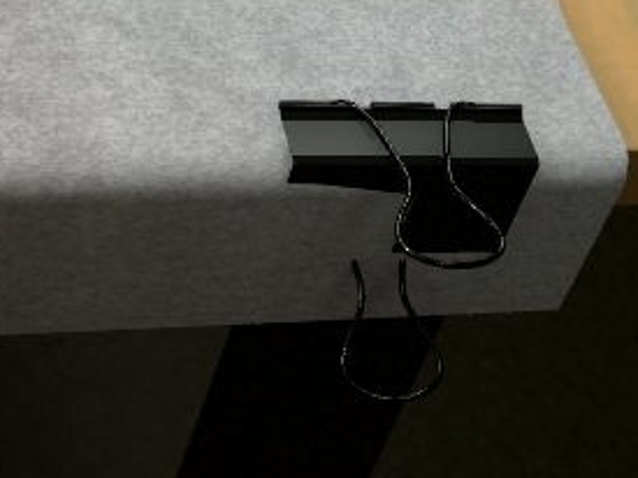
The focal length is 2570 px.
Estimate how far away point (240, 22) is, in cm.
70.9
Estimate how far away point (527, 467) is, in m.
1.548
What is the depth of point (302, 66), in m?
0.705
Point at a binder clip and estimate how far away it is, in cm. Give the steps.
Pixel: (397, 147)
Edges: (288, 182), (528, 186)
Size in pixels = √((528 - 288)² + (186 - 182)²) = 240 px
True size ≈ 6.9 cm
Distance = focal length · true size / size in pixels = 2570 · 6.9 / 240 = 73.9 cm
